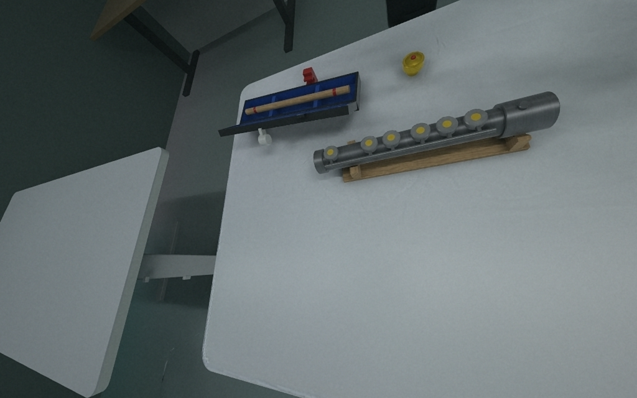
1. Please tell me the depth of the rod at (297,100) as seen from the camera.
Roughly 381 mm.
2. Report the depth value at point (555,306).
It's about 199 mm away.
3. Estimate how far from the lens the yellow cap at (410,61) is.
I'd estimate 308 mm.
